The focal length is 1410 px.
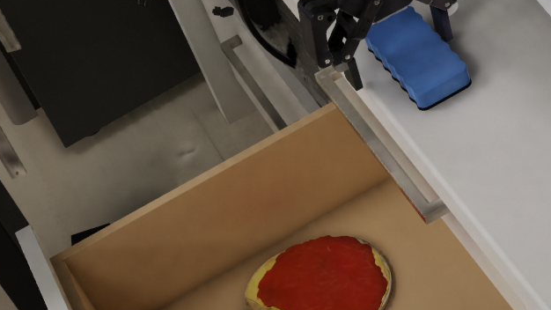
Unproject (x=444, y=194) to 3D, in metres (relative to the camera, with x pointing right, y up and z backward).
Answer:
(0.138, -0.032, -1.159)

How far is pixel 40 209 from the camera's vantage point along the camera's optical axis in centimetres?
251.9

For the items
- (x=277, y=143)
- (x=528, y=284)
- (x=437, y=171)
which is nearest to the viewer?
(x=528, y=284)

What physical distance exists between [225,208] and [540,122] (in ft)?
1.714

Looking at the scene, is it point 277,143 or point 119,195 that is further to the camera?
point 119,195

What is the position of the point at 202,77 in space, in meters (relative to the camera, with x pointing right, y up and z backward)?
(-0.137, 0.145, -2.627)

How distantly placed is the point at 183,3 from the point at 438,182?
1.227m

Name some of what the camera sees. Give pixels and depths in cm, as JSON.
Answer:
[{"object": "blue sponge", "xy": [427, 68], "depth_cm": 120.5}, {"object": "red ping pong paddle", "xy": [346, 297], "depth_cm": 156.4}]

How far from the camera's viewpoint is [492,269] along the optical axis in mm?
1271

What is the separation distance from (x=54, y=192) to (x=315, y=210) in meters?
0.988

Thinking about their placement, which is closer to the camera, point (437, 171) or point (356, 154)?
point (437, 171)

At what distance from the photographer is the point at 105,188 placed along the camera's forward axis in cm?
250.6

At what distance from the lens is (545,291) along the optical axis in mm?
1046

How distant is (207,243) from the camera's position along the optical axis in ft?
5.296

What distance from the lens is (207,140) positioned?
2.511m

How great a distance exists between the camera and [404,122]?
1201 mm

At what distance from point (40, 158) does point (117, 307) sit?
1038 mm

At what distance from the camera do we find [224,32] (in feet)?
7.410
